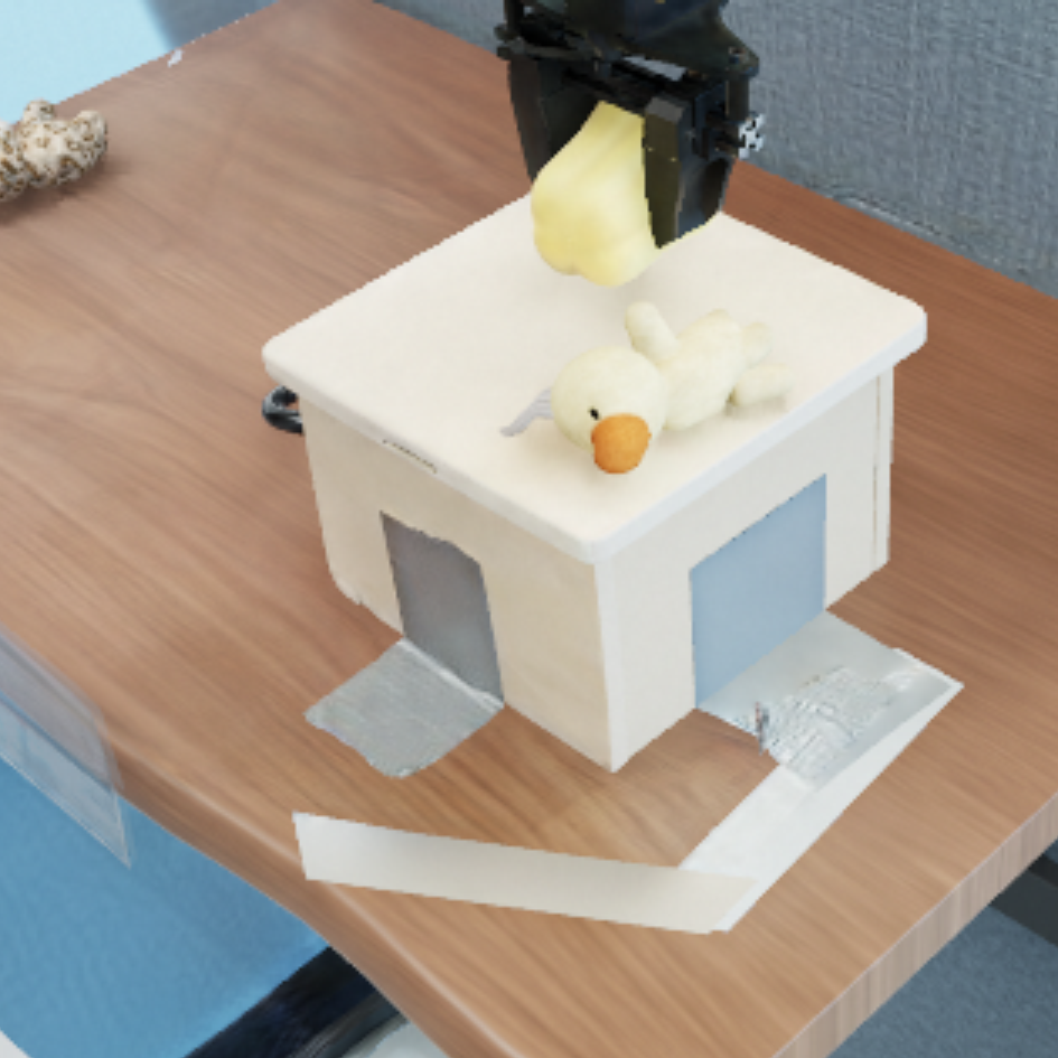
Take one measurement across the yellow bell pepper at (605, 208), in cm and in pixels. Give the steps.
Physical size ≈ 4.4 cm
Opposite edges: (561, 148), (647, 266)
Size in pixels = √((647 - 561)² + (266 - 148)²) = 146 px
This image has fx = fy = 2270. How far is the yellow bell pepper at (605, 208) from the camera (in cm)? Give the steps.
Distance from the camera = focal length · physical size / size in pixels = 2270 · 4.4 / 146 = 68.4 cm
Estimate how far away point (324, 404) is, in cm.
68.9
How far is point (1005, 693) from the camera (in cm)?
72.0
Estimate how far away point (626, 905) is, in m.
0.659
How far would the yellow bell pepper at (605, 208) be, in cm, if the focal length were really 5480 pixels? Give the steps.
Distance from the camera = focal length · physical size / size in pixels = 5480 · 4.4 / 146 = 165.2 cm
